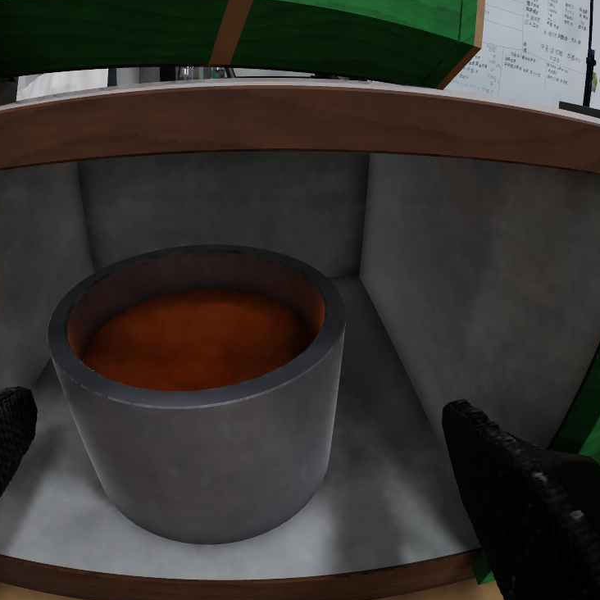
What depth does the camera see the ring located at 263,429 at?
72 mm
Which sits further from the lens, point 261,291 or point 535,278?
Point 261,291
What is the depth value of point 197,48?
63 mm
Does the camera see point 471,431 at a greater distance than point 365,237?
No
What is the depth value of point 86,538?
83 mm
